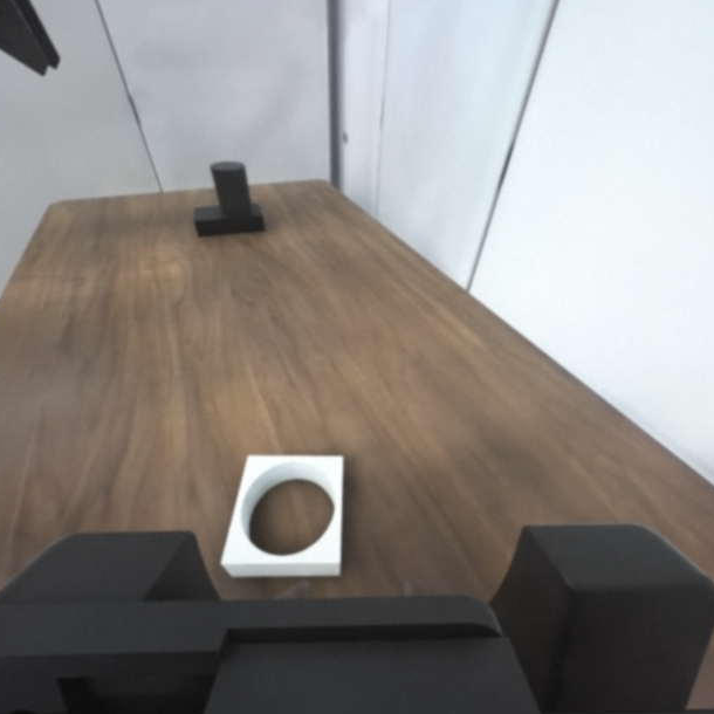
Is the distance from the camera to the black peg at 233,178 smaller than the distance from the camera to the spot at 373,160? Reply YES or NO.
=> YES
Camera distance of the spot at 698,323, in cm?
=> 26.1
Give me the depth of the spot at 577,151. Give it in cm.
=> 30.6
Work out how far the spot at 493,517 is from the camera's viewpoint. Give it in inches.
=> 9.9
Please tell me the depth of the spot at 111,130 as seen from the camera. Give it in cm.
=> 65.7
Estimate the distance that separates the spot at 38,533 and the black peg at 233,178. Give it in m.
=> 0.522
